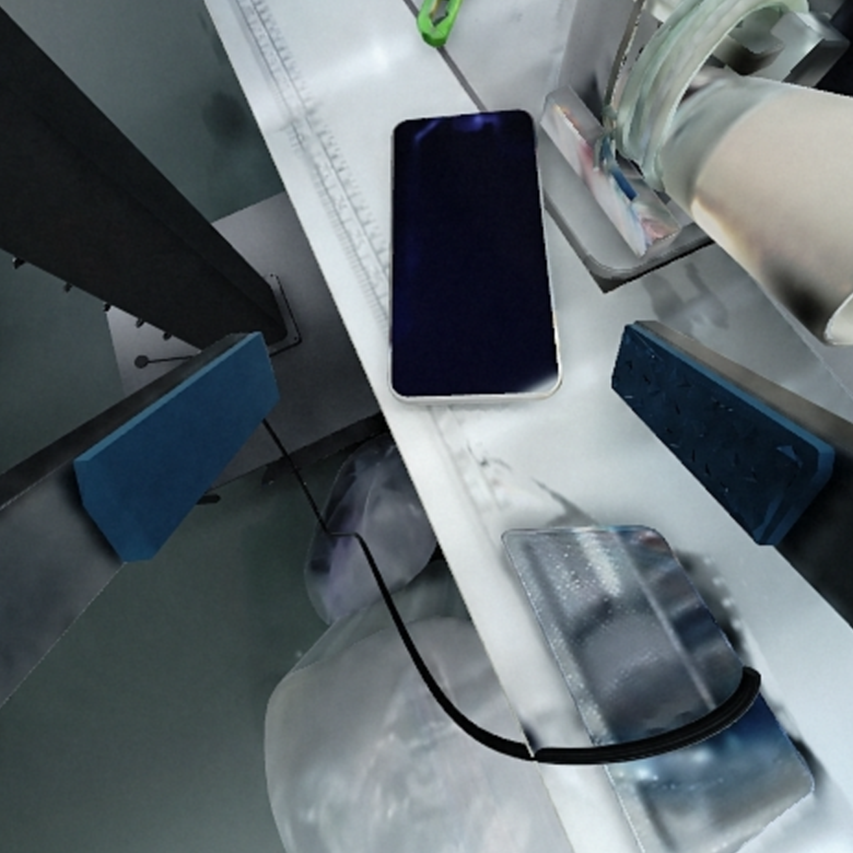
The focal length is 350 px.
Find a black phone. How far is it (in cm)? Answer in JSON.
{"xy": [455, 295], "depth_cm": 16.2}
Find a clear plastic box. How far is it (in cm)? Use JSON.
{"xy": [614, 597], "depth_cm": 13.1}
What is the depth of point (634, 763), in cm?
11.8
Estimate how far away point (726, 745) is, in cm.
11.8
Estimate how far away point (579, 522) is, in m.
0.14
